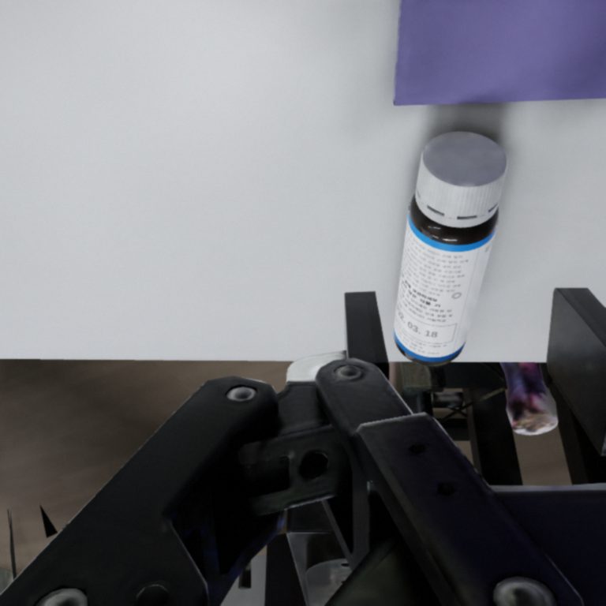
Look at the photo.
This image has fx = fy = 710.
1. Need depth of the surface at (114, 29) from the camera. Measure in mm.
About 161 mm from the camera.
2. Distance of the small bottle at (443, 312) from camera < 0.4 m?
Yes
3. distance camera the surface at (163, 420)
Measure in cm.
Close to 186.5 cm.
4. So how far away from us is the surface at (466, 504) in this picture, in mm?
It's 83 mm away.
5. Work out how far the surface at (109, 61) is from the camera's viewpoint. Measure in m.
0.168 m from the camera.
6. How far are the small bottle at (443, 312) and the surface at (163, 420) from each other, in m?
I get 1.738 m.
